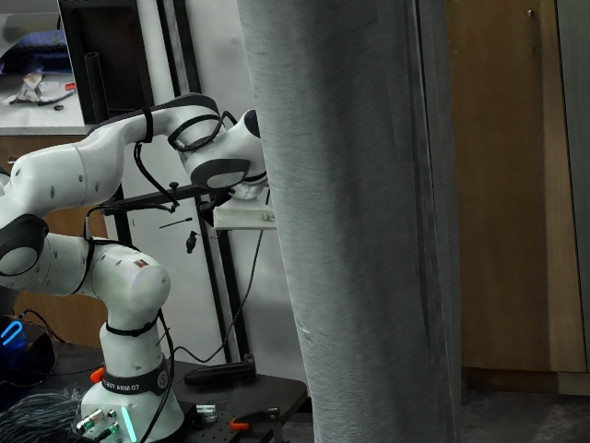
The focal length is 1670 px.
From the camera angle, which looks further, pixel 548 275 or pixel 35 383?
pixel 548 275

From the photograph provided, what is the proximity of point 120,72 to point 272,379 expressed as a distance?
1251 millimetres

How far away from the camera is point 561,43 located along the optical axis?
412.3cm

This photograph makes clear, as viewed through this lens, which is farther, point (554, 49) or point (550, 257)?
point (550, 257)

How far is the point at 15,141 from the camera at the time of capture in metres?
4.784

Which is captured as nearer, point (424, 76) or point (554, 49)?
point (424, 76)

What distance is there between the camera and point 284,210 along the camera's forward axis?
255.2 centimetres

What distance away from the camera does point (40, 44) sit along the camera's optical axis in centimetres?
506.1

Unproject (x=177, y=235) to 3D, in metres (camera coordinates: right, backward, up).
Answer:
(-0.323, -4.586, -0.039)

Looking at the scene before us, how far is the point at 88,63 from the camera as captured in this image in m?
3.261

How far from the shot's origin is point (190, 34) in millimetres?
4271

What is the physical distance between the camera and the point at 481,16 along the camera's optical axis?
415.6 centimetres

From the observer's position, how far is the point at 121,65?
438.4 cm

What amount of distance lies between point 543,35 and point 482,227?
1.893ft

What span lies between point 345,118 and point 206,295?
2203mm

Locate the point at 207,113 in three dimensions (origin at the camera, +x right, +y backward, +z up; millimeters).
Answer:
(-156, -2989, 194)

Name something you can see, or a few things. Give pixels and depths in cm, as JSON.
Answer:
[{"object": "dark gray cylinder", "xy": [197, 379], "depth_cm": 345.5}]

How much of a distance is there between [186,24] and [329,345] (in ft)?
5.876
